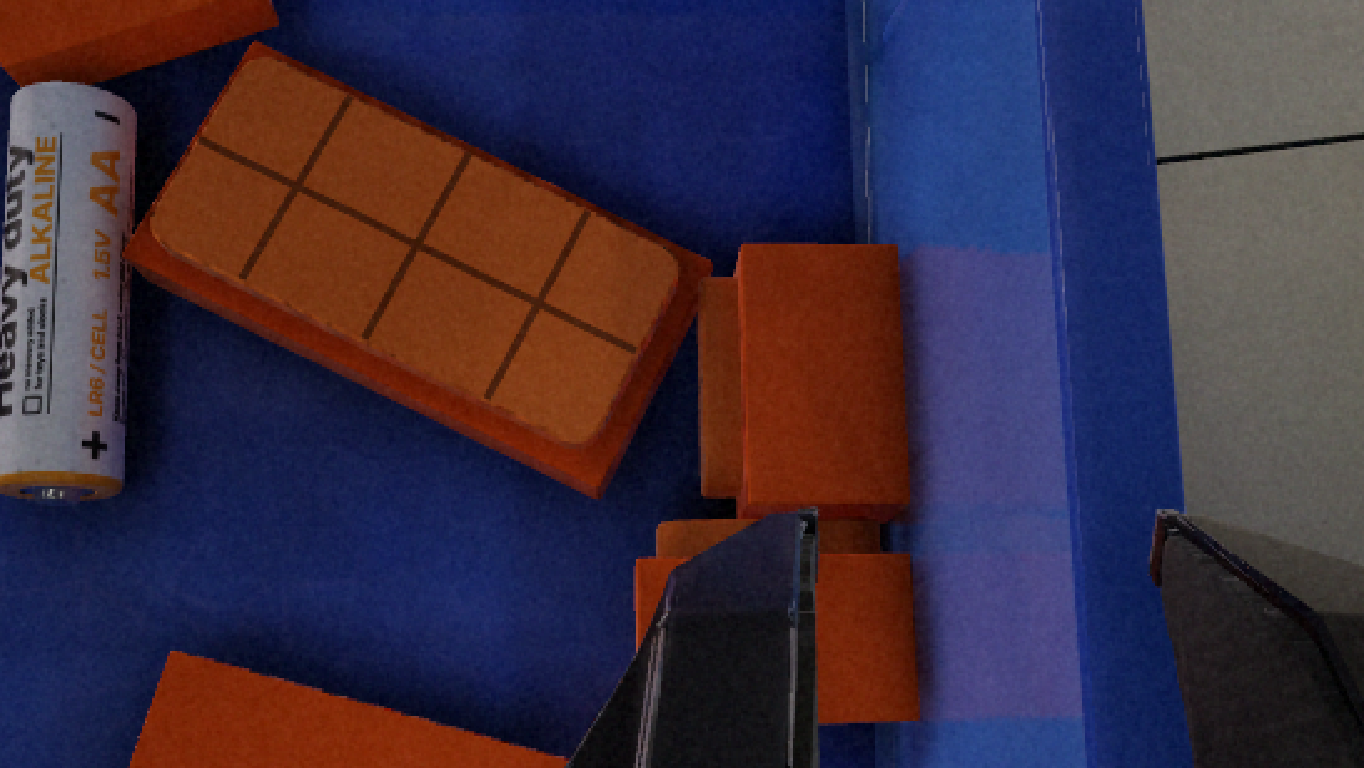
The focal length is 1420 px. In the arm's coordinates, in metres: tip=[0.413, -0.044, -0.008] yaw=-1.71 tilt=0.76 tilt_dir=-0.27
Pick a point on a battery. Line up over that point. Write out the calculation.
Battery: at (73, 283)
Going straight down, the gripper lands at: (847, 613)
Error right in the picture ≈ -0.090 m
Error up in the picture ≈ 0.038 m
Picture right, in the arm's axes = (cos(yaw), sin(yaw)) = (cos(-1.71), sin(-1.71)) = (-0.139, -0.990)
Picture up, in the arm's axes = (-sin(yaw), cos(yaw)) = (0.990, -0.139)
Move = error right × picture right + error up × picture up = -0.090 × (-0.139, -0.990) + 0.038 × (0.990, -0.139) = (0.050, 0.084) m
Goal = tip + move = (0.413, -0.044) + (0.050, 0.084) = (0.463, 0.040) m
Distance to move = √(0.050² + 0.084²) = 0.098 m
Lined up before the move (within 0.02 m)? 0.098 ≥ 0.02, so no
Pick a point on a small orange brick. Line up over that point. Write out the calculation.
Small orange brick: at (769, 400)
Going straight down, the gripper lands at: (847, 613)
Error right in the picture ≈ -0.009 m
Error up in the picture ≈ 0.025 m
Picture right, in the arm's axes = (cos(yaw), sin(yaw)) = (cos(-1.71), sin(-1.71)) = (-0.139, -0.990)
Picture up, in the arm's axes = (-sin(yaw), cos(yaw)) = (0.990, -0.139)
Move = error right × picture right + error up × picture up = -0.009 × (-0.139, -0.990) + 0.025 × (0.990, -0.139) = (0.026, 0.005) m
Goal = tip + move = (0.413, -0.044) + (0.026, 0.005) = (0.439, -0.039) m
Distance to move = √(0.026² + 0.005²) = 0.026 m
Lined up before the move (within 0.02 m)? 0.026 ≥ 0.02, so no
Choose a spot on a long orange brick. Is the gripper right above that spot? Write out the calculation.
Long orange brick: at (362, 270)
Going straight down, the gripper lands at: (847, 613)
Error right in the picture ≈ -0.057 m
Error up in the picture ≈ 0.040 m
Picture right, in the arm's axes = (cos(yaw), sin(yaw)) = (cos(-1.71), sin(-1.71)) = (-0.139, -0.990)
Picture up, in the arm's axes = (-sin(yaw), cos(yaw)) = (0.990, -0.139)
Move = error right × picture right + error up × picture up = -0.057 × (-0.139, -0.990) + 0.040 × (0.990, -0.139) = (0.048, 0.051) m
Goal = tip + move = (0.413, -0.044) + (0.048, 0.051) = (0.461, 0.007) m
Distance to move = √(0.048² + 0.051²) = 0.070 m
Lined up (within 0.02 m)? 0.070 ≥ 0.02, so no
